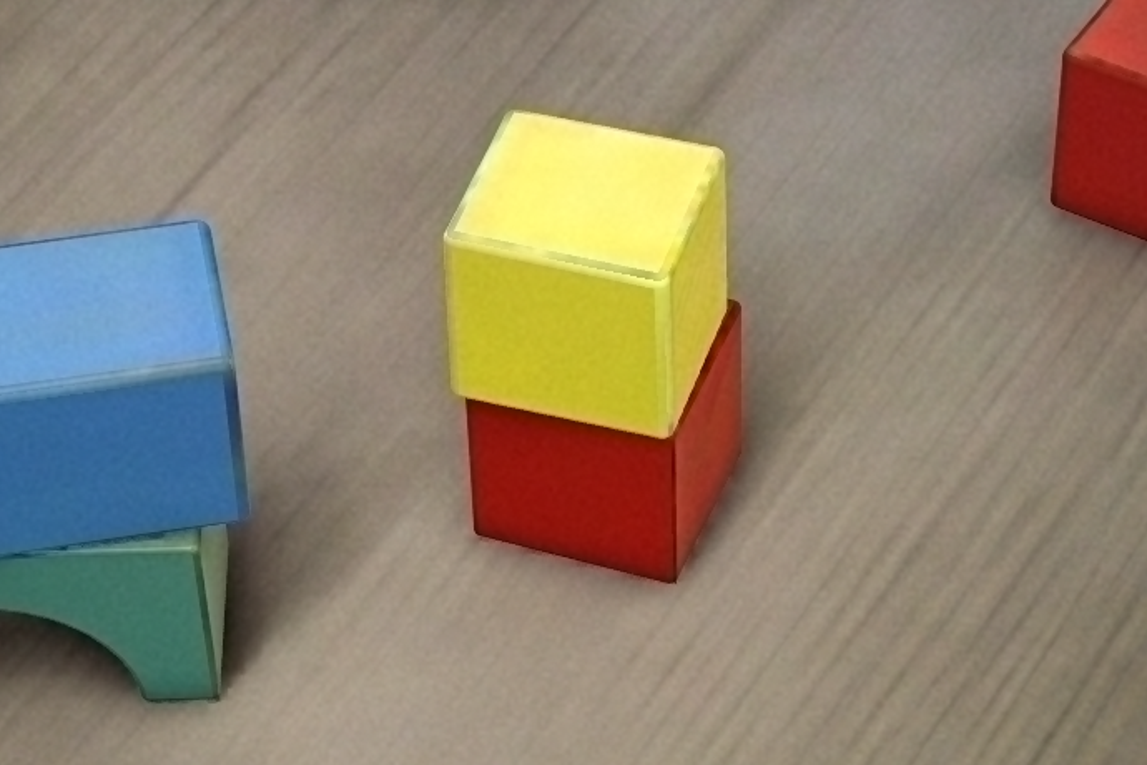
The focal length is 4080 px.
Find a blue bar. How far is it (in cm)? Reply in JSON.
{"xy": [24, 340], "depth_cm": 51.9}
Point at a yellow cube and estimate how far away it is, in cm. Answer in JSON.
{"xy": [571, 233], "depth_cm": 53.0}
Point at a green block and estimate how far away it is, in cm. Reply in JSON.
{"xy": [170, 609], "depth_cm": 54.0}
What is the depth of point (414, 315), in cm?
60.7
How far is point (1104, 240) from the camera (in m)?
0.613
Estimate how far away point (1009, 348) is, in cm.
59.7
